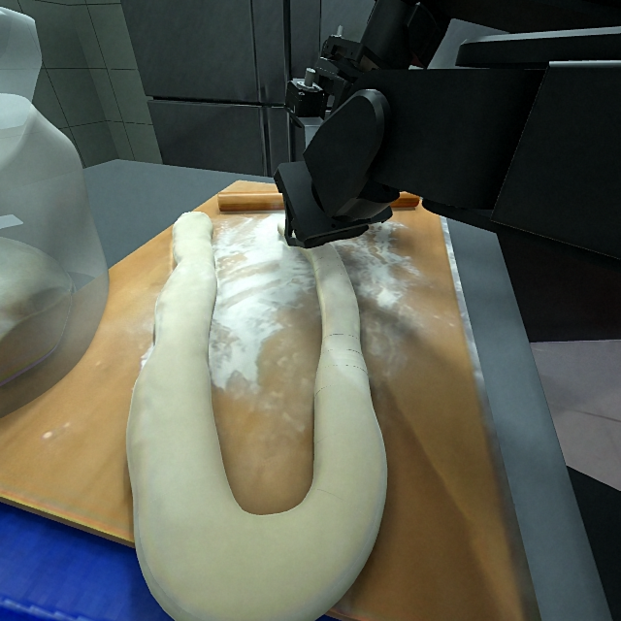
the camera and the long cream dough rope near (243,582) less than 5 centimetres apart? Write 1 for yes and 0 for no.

0

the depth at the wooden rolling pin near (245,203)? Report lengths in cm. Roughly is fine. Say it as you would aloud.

Forty-two centimetres

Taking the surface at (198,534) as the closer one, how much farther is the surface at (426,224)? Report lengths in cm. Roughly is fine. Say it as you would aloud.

Thirty centimetres

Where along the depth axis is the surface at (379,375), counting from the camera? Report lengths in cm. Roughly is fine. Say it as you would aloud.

Twenty-one centimetres

